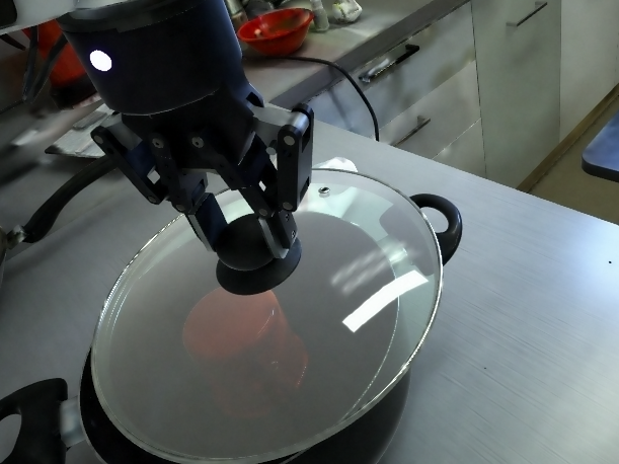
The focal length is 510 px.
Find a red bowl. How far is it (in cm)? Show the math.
Location: (283, 27)
Edges: (247, 44), (309, 23)
Span in the image = √((309 - 247)² + (44 - 23)²) = 65 px
Real span ≈ 13.5 cm
Depth = focal length · real span / span in the image = 510 · 13.5 / 65 = 105.9 cm
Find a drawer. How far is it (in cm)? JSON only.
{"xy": [397, 71], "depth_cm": 118.4}
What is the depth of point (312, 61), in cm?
102.3
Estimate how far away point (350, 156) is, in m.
0.73
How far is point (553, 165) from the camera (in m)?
2.04
